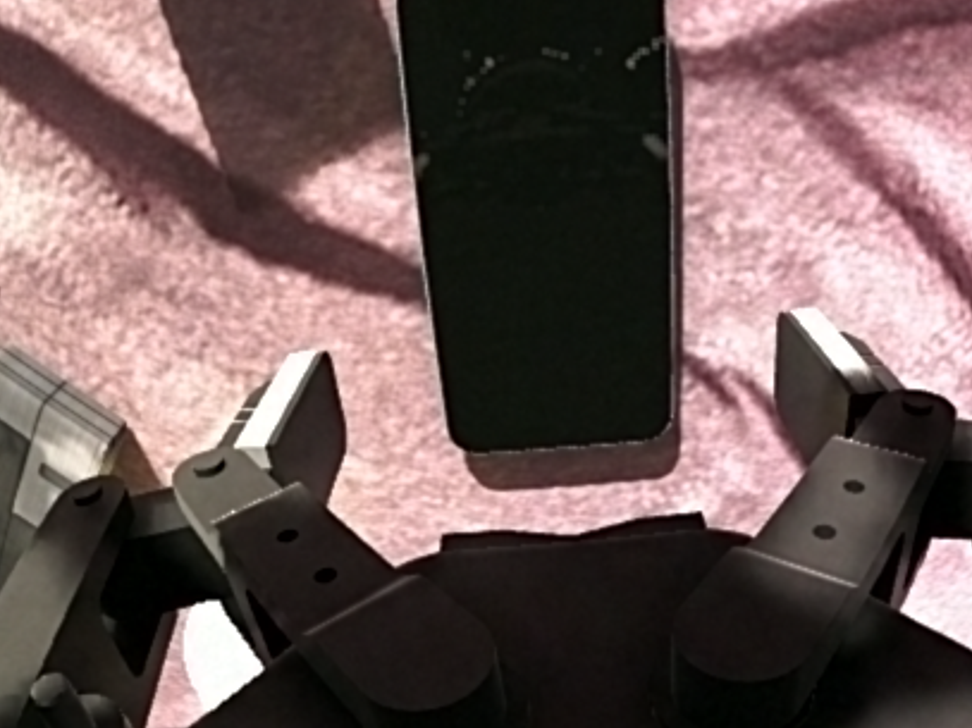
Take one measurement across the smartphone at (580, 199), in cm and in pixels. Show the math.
Actual span ≈ 7.1 cm
Endpoints: (415, 211), (672, 193)
Span in pixels = √((672 − 415)² + (211 − 193)²) = 258 px
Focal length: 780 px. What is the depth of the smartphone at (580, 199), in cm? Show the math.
Distance = focal length × actual span / span in pixels = 780 × 7.1 / 258 = 21.5 cm
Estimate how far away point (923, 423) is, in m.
0.099
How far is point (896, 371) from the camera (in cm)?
24.5
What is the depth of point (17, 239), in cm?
21.6
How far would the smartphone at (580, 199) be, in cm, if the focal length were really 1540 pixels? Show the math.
Distance = focal length × actual span / span in pixels = 1540 × 7.1 / 258 = 42.4 cm
